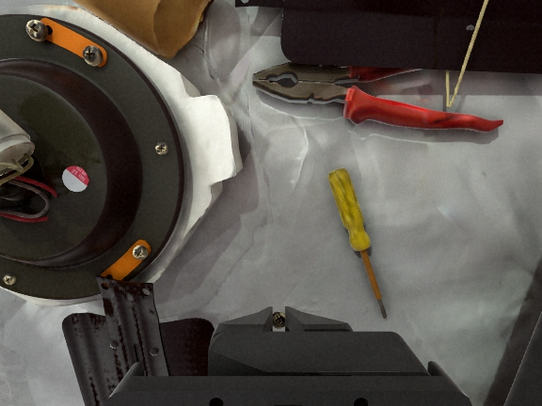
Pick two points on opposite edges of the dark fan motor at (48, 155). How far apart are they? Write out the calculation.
Real span ≈ 18.6 cm
Endpoints: (48, 16), (48, 298)
Span in the image = 298 - 16 = 282 px
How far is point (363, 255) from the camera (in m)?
0.261
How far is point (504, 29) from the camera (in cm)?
21.9
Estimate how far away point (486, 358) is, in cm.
29.3
